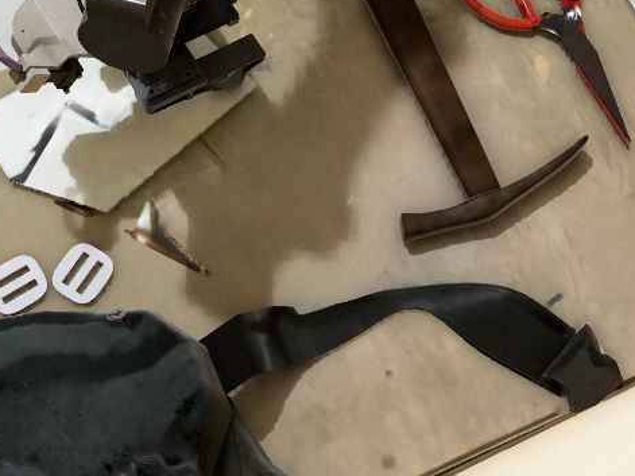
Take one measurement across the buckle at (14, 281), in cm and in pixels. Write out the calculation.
True size: about 3.9 cm
Endpoints: (4, 263), (28, 306)
Size in the image = sqrt((28 - 4)^2 + (306 - 263)^2) = 49 px
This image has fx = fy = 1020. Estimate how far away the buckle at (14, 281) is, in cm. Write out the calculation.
Distance = focal length * true size / size in the image = 1020 * 3.9 / 49 = 81.2 cm
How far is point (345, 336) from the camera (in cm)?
77.9
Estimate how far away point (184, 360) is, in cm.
62.8
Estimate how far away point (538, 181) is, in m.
0.796
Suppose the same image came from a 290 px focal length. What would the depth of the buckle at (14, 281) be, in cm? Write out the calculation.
Distance = focal length * true size / size in the image = 290 * 3.9 / 49 = 23.1 cm
